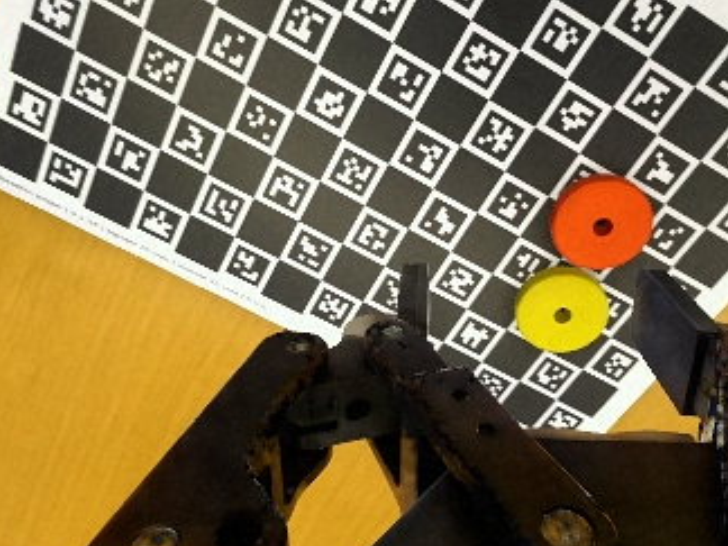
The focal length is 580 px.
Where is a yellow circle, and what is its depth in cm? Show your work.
Pixel: (538, 326)
Endpoints: (529, 341), (592, 277)
Span in the image = sqrt((592 - 529)^2 + (341 - 277)^2) = 90 px
Physical span: about 3.8 cm
Distance from the camera = focal length * physical span / span in the image = 580 * 3.8 / 90 = 24.5 cm
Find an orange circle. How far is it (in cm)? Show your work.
Pixel: (605, 187)
Endpoints: (564, 258), (635, 186)
Span in the image = sqrt((635 - 564)^2 + (258 - 186)^2) = 101 px
Physical span: about 3.8 cm
Distance from the camera = focal length * physical span / span in the image = 580 * 3.8 / 101 = 21.8 cm
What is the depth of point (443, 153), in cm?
22.3
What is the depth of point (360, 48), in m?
0.21
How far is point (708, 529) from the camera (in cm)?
7.6
